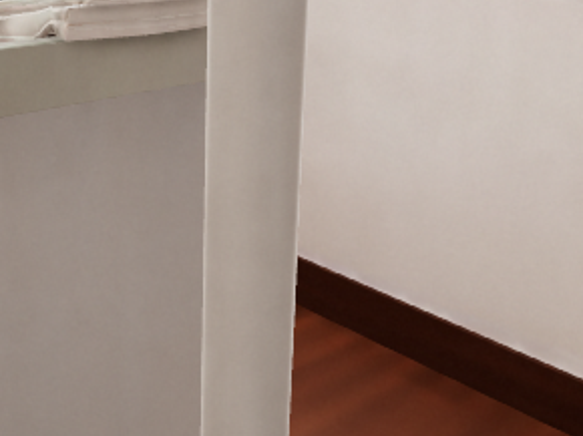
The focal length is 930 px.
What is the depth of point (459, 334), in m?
1.573
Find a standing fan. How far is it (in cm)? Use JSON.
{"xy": [272, 43], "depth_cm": 28.2}
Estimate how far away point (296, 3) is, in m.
0.283
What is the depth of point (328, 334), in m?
1.744
